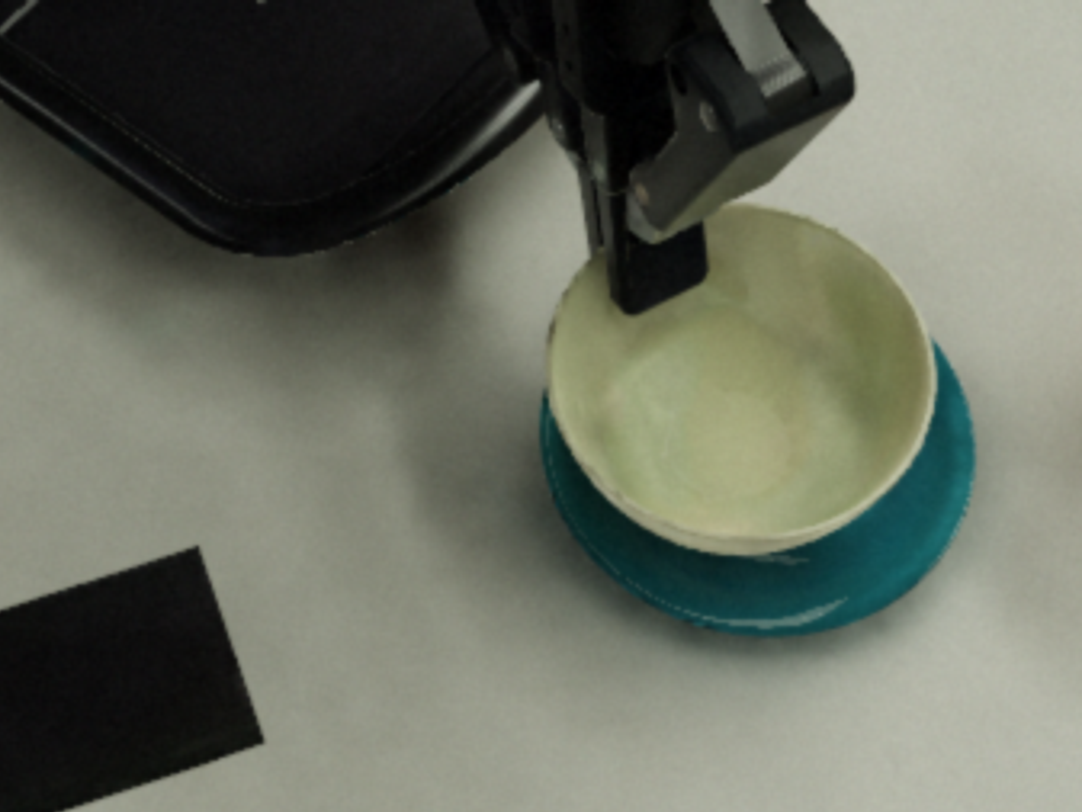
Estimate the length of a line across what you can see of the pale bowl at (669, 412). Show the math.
Actual span ≈ 8.0 cm
Edge pixels: (568, 444), (921, 317)
Apparent span = √((921 − 568)² + (444 − 317)²) = 375 px
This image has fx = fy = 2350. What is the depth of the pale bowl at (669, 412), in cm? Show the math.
Depth = focal length × actual span ÷ apparent span = 2350 × 8.0 ÷ 375 = 50.1 cm
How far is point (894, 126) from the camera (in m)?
0.58
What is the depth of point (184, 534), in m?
0.53
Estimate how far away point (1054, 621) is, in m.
0.53
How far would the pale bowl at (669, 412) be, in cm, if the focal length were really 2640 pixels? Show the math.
Depth = focal length × actual span ÷ apparent span = 2640 × 8.0 ÷ 375 = 56.3 cm
